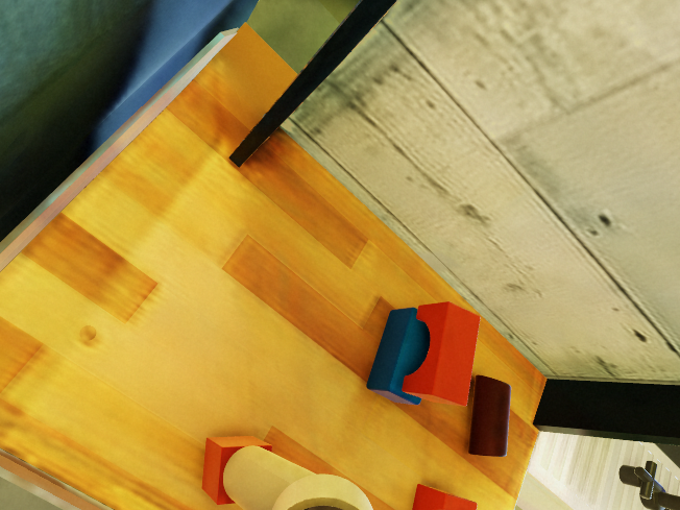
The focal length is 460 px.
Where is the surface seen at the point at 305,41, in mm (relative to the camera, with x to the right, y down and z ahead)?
(-79, -474, 1034)

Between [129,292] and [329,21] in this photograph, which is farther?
[329,21]

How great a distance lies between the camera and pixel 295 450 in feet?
0.939

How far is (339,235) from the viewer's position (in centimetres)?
33.4

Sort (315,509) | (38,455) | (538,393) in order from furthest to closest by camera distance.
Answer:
(538,393) > (38,455) > (315,509)

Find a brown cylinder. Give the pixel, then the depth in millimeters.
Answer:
(490, 409), 348 millimeters

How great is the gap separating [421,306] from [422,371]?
4.7 centimetres

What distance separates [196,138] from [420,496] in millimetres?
287

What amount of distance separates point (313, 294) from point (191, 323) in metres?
0.085

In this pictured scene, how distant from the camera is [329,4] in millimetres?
1090

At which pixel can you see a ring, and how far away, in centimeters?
(315, 491), 15.7 centimeters

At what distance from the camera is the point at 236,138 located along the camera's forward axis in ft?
1.002

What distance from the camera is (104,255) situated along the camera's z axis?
0.250 m

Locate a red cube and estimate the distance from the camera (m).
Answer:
(212, 474), 0.240 m

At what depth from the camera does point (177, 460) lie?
24.9 centimetres

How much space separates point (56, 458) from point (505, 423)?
0.969ft

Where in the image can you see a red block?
(452,350)

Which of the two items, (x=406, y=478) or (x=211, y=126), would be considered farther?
(x=406, y=478)

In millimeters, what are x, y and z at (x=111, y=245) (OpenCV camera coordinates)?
(-129, -5, 252)

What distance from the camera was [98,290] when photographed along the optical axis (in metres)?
0.245

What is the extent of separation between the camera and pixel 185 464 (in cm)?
25.1
